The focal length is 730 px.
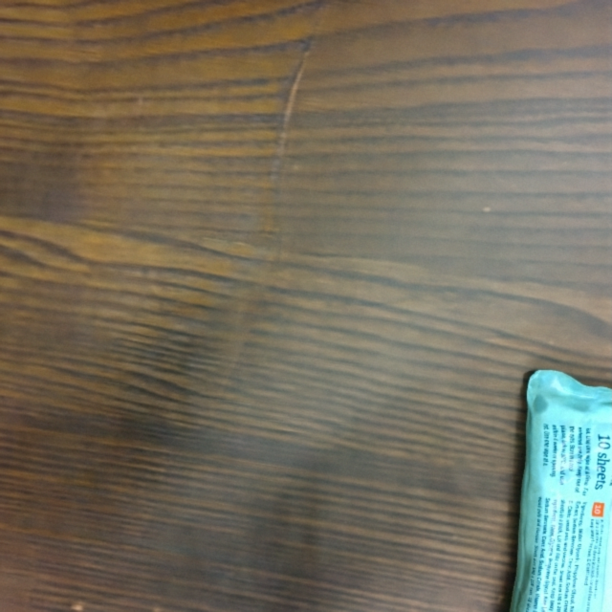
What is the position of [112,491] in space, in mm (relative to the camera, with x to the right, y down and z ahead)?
(-75, 72, 281)

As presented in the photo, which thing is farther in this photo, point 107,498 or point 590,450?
point 107,498

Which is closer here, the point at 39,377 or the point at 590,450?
the point at 590,450

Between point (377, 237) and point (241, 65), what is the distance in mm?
83

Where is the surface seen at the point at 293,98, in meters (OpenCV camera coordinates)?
(-0.005, -0.078, 0.273)

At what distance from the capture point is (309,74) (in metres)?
0.272

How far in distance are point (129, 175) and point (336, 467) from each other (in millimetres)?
136

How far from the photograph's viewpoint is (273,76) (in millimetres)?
273

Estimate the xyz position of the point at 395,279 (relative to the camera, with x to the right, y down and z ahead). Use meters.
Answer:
(0.034, -0.010, 0.272)

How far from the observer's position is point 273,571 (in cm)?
27.8

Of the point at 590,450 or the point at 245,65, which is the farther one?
the point at 245,65

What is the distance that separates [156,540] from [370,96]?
0.188 meters

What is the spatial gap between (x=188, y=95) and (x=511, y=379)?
16.2 centimetres

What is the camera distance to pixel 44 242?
0.279 metres

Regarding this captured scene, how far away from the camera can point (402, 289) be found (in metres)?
0.272

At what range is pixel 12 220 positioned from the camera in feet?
0.918

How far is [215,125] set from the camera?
0.275 meters

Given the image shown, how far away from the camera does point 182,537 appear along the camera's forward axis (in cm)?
27.9

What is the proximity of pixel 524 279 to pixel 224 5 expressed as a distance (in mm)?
153

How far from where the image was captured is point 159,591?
0.281 m

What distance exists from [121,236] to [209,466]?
0.094 meters
